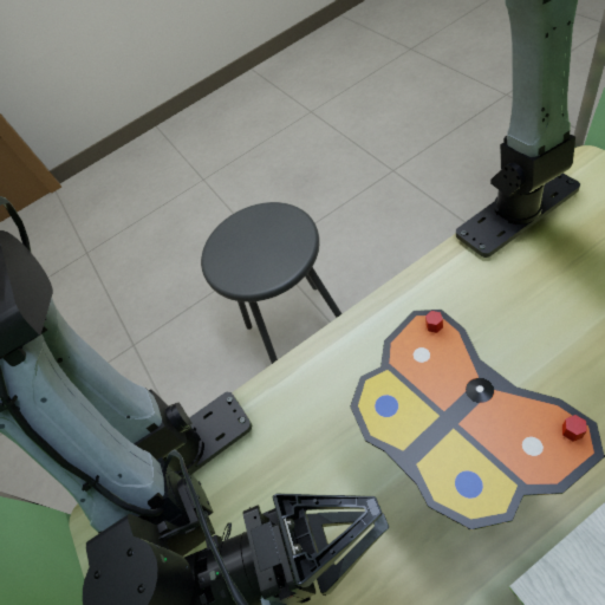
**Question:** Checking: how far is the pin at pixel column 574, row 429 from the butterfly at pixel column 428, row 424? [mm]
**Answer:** 116

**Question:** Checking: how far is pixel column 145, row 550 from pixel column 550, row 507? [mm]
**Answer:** 443

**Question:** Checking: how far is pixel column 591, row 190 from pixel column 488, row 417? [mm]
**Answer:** 531

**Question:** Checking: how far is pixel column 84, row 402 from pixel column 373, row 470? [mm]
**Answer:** 369

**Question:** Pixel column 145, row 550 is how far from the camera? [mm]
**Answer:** 348

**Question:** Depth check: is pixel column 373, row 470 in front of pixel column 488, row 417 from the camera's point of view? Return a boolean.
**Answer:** false

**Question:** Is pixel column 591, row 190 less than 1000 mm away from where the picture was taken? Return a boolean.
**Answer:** true

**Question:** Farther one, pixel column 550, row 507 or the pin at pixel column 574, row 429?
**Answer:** pixel column 550, row 507

